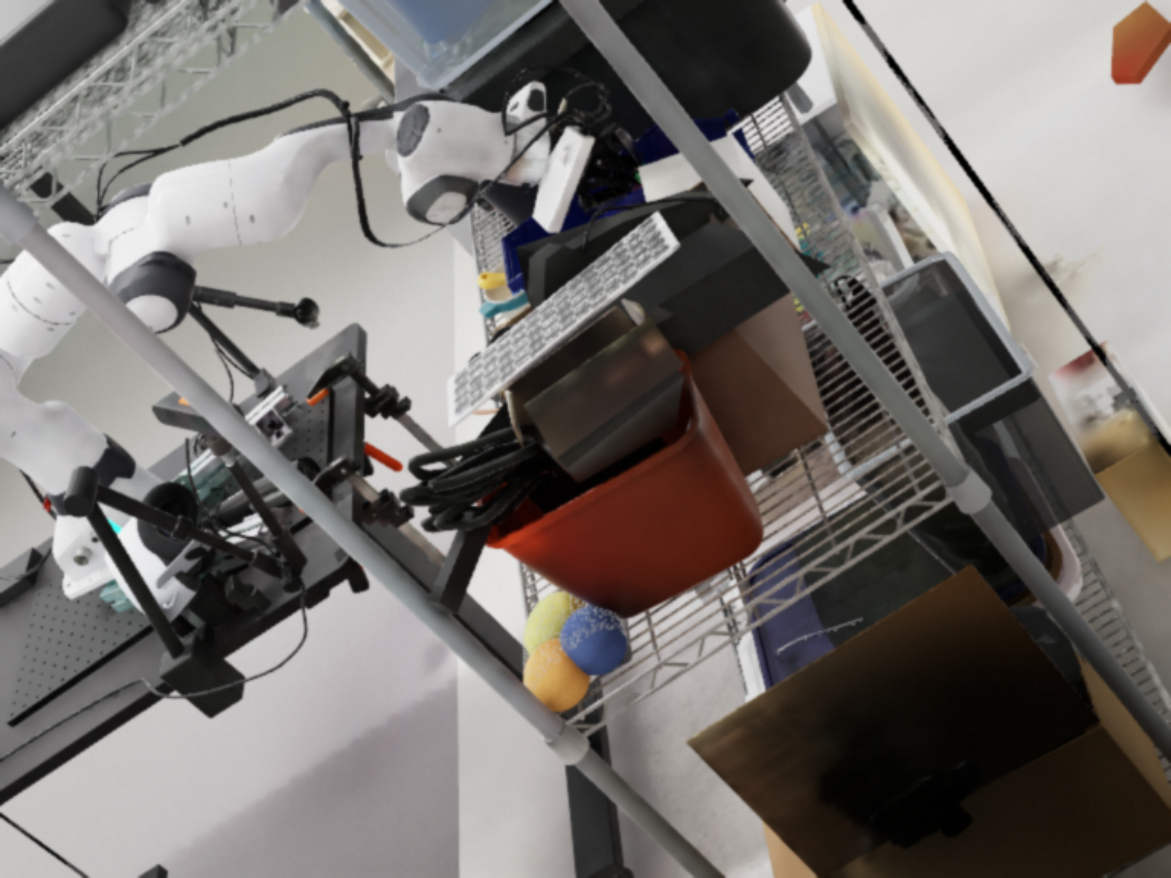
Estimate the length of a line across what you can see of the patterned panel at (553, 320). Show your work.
Actual size: about 29.5 cm
Opposite edges: (448, 405), (669, 228)
Size in pixels = sqrt((669 - 448)^2 + (405 - 228)^2) = 283 px
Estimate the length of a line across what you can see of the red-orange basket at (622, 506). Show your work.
Actual size: about 29.0 cm
Opposite edges: (452, 530), (715, 422)
Size in pixels = sqrt((715 - 452)^2 + (530 - 422)^2) = 284 px
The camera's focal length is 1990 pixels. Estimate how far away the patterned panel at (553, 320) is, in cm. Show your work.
Distance = focal length * actual size / size in pixels = 1990 * 29.5 / 283 = 207.4 cm
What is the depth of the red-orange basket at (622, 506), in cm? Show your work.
Distance = focal length * actual size / size in pixels = 1990 * 29.0 / 284 = 203.2 cm
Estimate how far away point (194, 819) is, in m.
3.937
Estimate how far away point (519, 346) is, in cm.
208.3
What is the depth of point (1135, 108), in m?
3.555
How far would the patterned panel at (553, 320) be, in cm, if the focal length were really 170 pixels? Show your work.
Distance = focal length * actual size / size in pixels = 170 * 29.5 / 283 = 17.7 cm
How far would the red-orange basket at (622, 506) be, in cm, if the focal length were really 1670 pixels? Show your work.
Distance = focal length * actual size / size in pixels = 1670 * 29.0 / 284 = 170.5 cm
